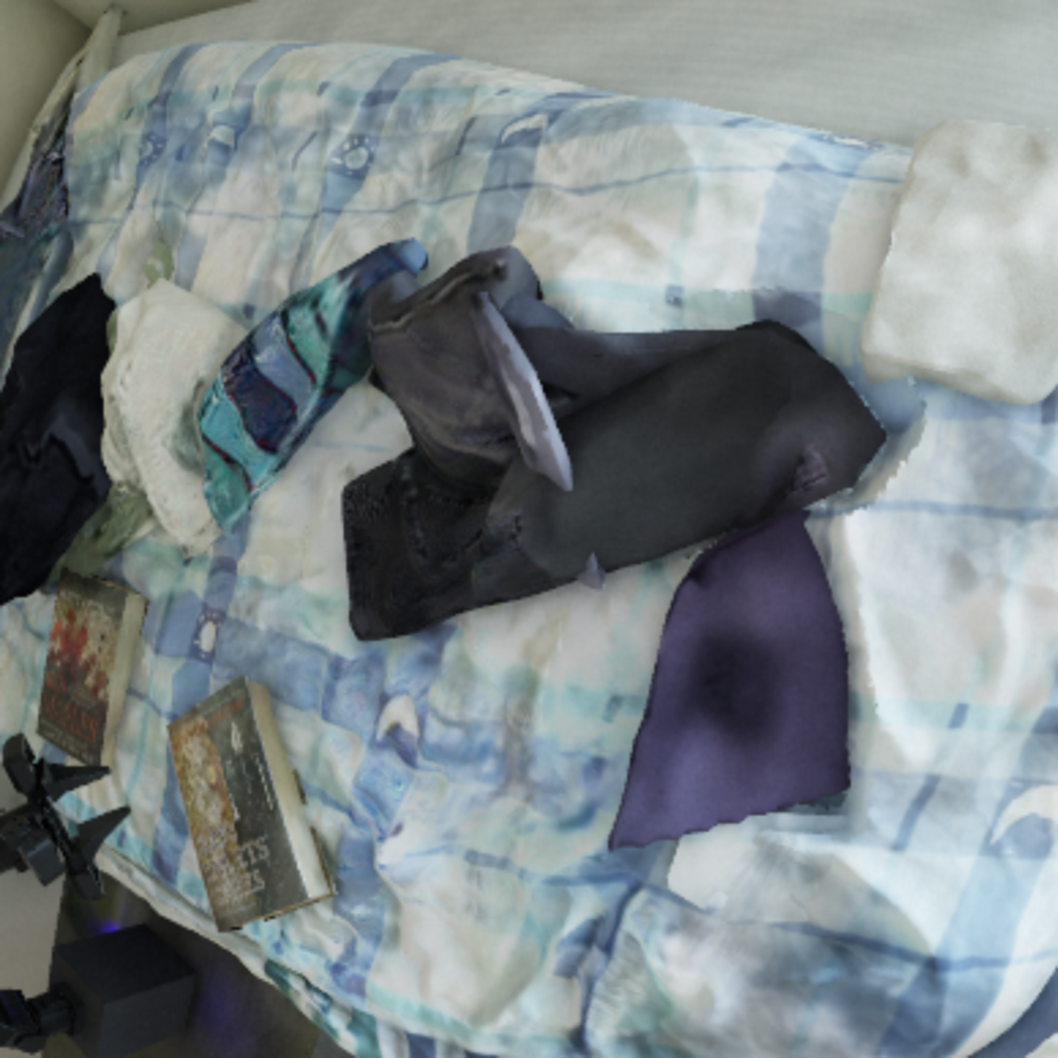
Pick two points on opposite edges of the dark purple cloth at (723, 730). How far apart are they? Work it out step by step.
Actual size ≈ 19.5 cm
Endpoints: (683, 578), (746, 817)
Size in pixels = √((746 - 683)² + (817 - 578)²) = 247 px
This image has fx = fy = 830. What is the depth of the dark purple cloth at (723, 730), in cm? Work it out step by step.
Distance = focal length × actual size / size in pixels = 830 × 19.5 / 247 = 65.5 cm
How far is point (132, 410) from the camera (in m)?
0.87
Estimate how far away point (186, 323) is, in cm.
88.2
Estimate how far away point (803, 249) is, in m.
0.62
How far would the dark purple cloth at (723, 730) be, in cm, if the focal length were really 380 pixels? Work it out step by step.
Distance = focal length × actual size / size in pixels = 380 × 19.5 / 247 = 30.0 cm
